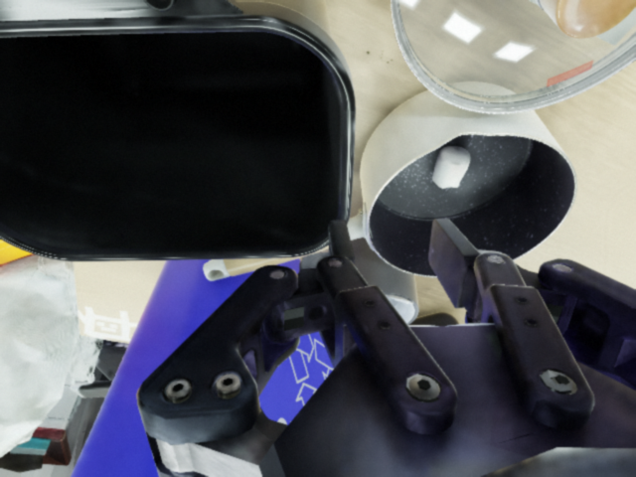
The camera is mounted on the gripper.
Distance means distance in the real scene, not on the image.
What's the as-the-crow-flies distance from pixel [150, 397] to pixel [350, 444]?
0.039 metres

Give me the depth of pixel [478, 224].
0.403 metres

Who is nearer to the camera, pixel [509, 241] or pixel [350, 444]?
pixel [350, 444]

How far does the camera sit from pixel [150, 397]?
0.076 metres

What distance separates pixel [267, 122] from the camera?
0.298 metres

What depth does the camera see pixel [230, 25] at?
0.129 metres

